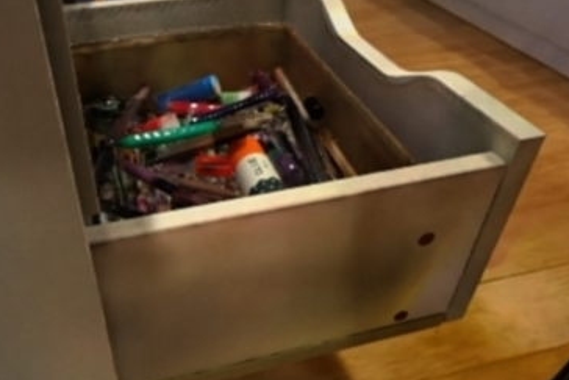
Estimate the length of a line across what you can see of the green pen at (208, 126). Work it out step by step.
Actual span ≈ 11.2 cm
Endpoints: (115, 143), (271, 115)
Apparent span = √((271 − 115)² + (143 − 115)²) = 158 px
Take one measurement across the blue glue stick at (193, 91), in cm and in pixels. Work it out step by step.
Actual span ≈ 5.2 cm
Endpoints: (158, 105), (218, 83)
Apparent span = √((218 − 158)² + (105 − 83)²) = 64 px
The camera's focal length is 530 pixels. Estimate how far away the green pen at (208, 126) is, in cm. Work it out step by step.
Depth = focal length × actual span / apparent span = 530 × 11.2 / 158 = 37.6 cm
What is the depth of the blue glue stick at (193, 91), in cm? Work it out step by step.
Depth = focal length × actual span / apparent span = 530 × 5.2 / 64 = 43.1 cm
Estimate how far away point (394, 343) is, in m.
0.757
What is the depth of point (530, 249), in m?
0.894
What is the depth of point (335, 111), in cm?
38.7
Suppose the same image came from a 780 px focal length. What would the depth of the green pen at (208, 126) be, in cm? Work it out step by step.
Depth = focal length × actual span / apparent span = 780 × 11.2 / 158 = 55.3 cm
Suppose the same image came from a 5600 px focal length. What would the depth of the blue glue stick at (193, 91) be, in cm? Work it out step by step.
Depth = focal length × actual span / apparent span = 5600 × 5.2 / 64 = 455.0 cm
